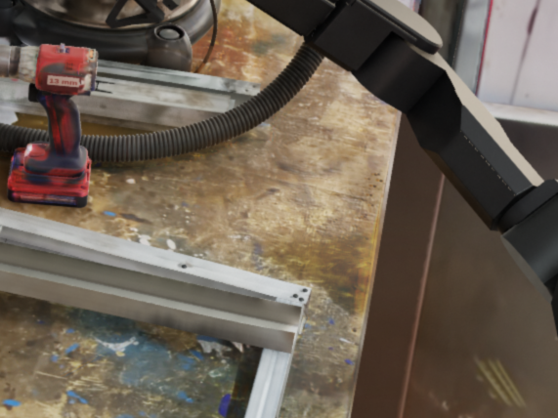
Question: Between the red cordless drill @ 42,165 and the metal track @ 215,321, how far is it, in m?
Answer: About 0.39 m, straight-line.

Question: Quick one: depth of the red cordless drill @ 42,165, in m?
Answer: Estimated at 2.42 m.

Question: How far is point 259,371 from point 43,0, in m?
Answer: Around 0.79 m.

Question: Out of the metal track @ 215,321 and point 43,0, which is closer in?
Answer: It's the metal track @ 215,321.

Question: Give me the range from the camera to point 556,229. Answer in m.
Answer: It's about 2.25 m away.

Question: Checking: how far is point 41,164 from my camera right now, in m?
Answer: 2.42 m from the camera.

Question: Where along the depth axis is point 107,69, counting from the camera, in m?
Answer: Approximately 2.64 m.

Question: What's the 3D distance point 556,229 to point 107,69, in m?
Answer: About 0.76 m.

